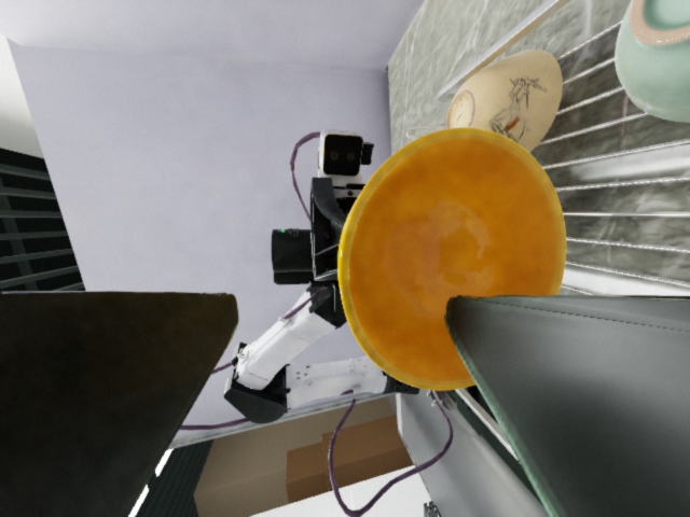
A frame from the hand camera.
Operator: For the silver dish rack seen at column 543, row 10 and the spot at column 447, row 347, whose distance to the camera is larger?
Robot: silver dish rack seen at column 543, row 10
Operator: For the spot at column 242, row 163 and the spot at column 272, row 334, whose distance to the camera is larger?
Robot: spot at column 242, row 163
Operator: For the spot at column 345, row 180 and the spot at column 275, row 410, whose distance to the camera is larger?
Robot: spot at column 275, row 410
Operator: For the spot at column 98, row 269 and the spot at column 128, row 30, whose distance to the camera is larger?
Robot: spot at column 98, row 269
